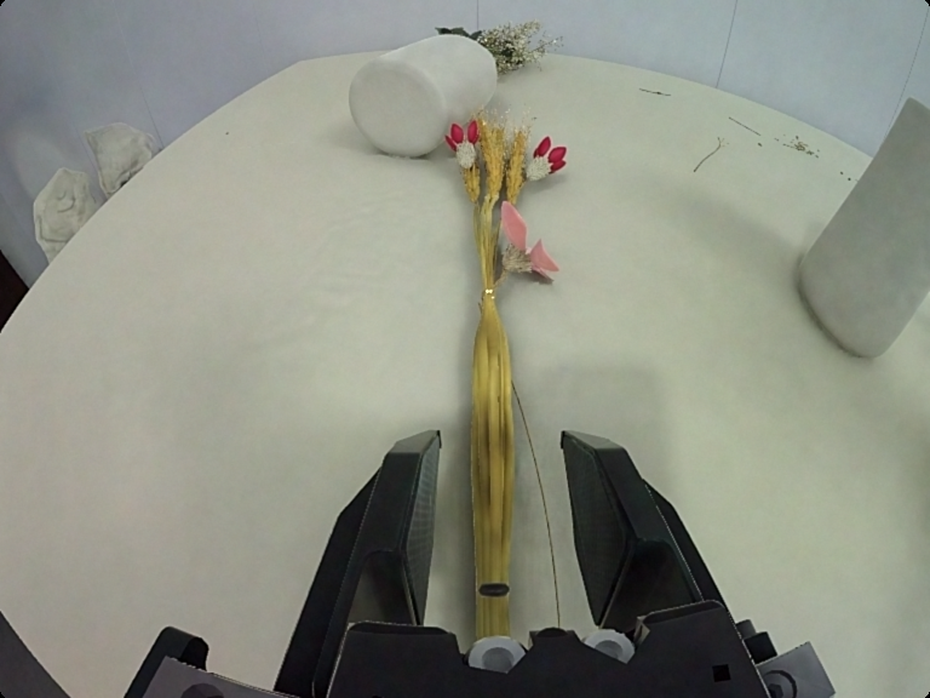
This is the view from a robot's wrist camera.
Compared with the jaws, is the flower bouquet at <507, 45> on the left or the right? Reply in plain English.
Measured against the claw, the flower bouquet at <507, 45> lies right.
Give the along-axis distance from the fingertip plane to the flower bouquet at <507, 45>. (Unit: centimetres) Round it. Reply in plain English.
The flower bouquet at <507, 45> lies ahead of the gripper tips, along the gripper axis, by 35 centimetres.
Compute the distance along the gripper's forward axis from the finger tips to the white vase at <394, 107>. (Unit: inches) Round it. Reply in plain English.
Projected onto the approach axis, the distance from the fingertips to the white vase at <394, 107> comes to 7 inches.
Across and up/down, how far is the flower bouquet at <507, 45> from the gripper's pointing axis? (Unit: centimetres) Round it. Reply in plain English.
The alignment correction needed for the flower bouquet at <507, 45> in the gripper's own frame is 3 centimetres right and 25 centimetres up.
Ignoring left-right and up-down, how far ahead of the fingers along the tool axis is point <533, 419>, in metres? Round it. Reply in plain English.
In the gripper's forward direction, the gap from the tips to point <533, 419> measures 0.03 metres.
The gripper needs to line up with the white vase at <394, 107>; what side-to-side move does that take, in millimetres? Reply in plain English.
The off-center distance of the white vase at <394, 107> from the gripper centerline is 61 millimetres left.
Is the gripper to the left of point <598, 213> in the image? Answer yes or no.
yes
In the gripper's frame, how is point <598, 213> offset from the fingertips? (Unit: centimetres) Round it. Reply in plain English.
Using the gripper's own axes, the move from the fingertips to point <598, 213> is 6 centimetres right, 6 centimetres up and 14 centimetres forward.
